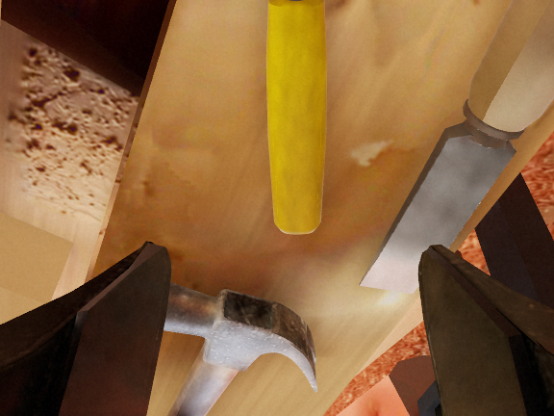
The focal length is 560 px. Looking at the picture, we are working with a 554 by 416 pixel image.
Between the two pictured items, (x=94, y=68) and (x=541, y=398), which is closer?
(x=541, y=398)

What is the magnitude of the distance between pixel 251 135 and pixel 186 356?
0.183m

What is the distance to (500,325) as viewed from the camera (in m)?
0.090

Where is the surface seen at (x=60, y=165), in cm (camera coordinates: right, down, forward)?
(-19.4, -3.8, 50.2)

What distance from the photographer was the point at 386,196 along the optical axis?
0.274 metres

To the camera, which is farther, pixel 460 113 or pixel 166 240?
pixel 166 240

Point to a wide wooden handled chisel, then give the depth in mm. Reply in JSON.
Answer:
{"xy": [457, 173], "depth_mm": 243}

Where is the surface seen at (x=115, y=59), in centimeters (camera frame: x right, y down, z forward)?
(-13.4, -12.4, 46.6)

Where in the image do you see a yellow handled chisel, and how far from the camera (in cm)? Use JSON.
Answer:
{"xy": [296, 33], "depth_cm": 20.0}

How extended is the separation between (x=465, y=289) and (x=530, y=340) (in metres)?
0.024

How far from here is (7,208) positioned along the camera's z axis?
1.763 ft

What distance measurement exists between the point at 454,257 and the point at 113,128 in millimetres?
397

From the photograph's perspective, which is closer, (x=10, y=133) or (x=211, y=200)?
(x=211, y=200)

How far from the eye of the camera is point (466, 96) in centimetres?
23.6

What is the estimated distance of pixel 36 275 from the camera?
0.520m

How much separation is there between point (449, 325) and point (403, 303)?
21.6cm

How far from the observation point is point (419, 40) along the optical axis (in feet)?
0.721

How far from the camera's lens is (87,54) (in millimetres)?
447

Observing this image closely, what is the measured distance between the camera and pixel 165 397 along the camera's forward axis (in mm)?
405
